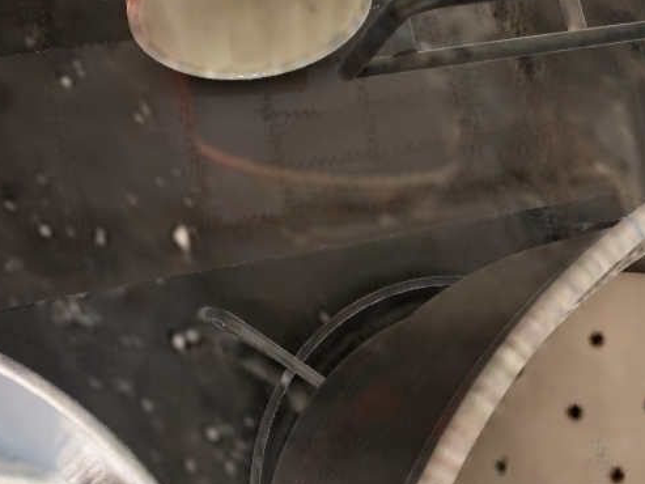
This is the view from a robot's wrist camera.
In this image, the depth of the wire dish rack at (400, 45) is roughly 195 mm.
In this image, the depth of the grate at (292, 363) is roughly 298 mm.
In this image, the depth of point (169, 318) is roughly 339 mm.
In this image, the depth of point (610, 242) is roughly 92 mm.
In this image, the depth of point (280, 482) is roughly 205 mm.
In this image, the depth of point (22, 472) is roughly 270 mm.
